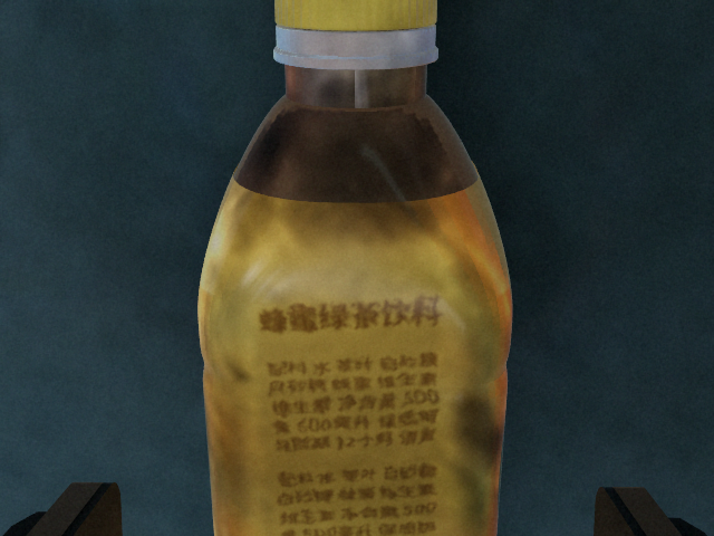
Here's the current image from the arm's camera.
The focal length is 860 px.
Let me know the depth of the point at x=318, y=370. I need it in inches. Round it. 6 in.
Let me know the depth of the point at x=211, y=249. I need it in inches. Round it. 6 in.
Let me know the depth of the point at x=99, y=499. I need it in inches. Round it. 5 in.
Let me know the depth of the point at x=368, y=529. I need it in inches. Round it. 7 in.
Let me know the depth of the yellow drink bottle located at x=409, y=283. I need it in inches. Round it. 6 in.
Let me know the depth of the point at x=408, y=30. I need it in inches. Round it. 6 in.
